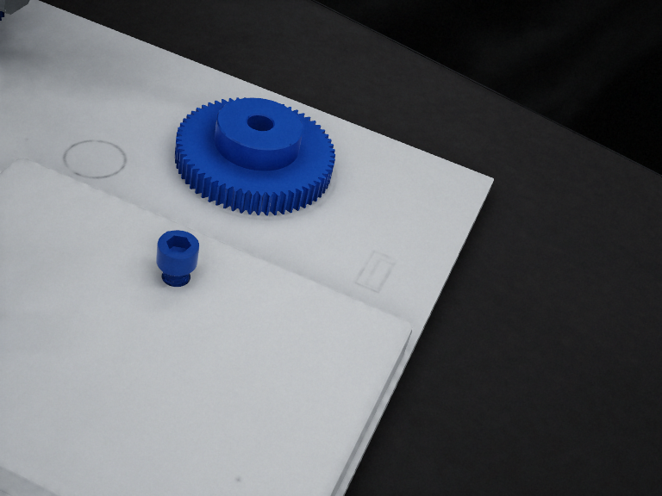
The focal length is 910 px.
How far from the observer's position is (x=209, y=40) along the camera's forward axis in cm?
44.0

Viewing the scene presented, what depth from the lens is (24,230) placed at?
294 mm

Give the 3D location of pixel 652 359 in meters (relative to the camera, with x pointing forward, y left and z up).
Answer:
(0.334, -0.118, -0.041)

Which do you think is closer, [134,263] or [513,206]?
[134,263]

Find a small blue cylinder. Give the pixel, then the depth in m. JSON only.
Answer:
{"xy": [173, 251], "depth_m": 0.285}

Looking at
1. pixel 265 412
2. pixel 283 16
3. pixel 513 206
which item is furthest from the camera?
pixel 283 16

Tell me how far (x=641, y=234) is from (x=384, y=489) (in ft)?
0.59

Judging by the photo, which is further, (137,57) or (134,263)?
(137,57)

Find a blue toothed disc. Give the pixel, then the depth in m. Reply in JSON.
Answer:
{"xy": [278, 174], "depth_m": 0.345}

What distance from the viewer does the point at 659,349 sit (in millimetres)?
338

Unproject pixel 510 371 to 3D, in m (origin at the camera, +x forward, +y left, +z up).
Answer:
(0.317, -0.063, -0.043)

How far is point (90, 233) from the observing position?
0.30 m

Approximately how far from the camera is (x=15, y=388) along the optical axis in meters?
0.25

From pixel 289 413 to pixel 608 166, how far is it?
230 millimetres

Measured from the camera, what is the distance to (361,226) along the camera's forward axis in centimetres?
34.6

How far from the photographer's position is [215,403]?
0.26m

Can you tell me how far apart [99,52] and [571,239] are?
0.22 meters

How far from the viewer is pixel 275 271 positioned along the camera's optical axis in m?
0.30

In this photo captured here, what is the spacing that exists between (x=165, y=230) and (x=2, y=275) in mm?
55
